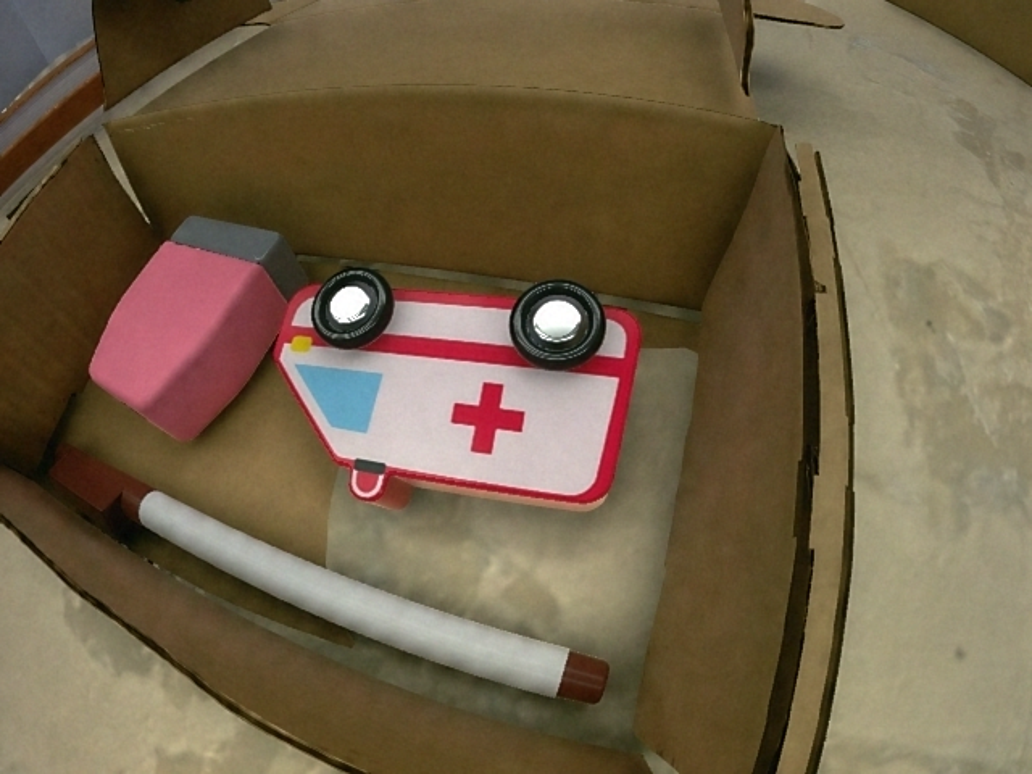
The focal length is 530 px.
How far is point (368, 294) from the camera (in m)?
0.095
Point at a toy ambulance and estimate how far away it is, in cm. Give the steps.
Position in the image: (515, 423)
Edges: (448, 491), (461, 293)
Span in the image = √((461 − 448)² + (491 − 293)²) = 198 px
True span ≈ 3.6 cm
Depth = focal length × true span / span in the image = 530 × 3.6 / 198 = 9.6 cm
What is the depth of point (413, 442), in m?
0.089
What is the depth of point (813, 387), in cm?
6.1
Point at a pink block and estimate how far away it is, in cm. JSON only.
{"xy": [212, 344], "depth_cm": 10.3}
